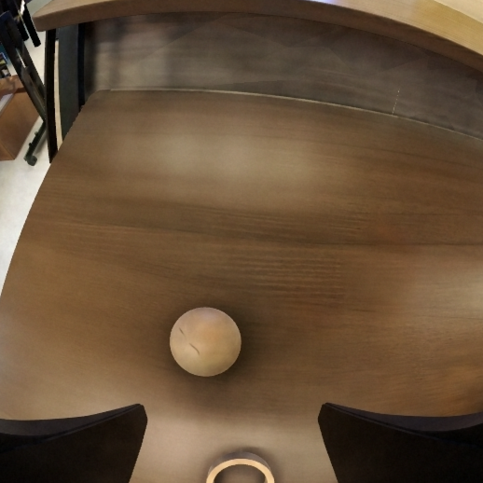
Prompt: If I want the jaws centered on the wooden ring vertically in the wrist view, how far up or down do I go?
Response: Down: 70 mm.

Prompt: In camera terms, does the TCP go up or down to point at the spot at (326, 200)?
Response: Up.

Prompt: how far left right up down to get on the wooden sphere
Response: Left: 21 mm, up: 3 mm.

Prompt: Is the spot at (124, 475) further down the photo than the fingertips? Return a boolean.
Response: True.

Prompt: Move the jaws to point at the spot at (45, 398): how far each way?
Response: Left: 134 mm, down: 64 mm.

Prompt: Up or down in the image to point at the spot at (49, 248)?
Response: Up.

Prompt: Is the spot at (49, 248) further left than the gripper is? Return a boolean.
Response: True

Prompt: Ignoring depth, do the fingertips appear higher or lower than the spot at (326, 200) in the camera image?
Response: Lower.

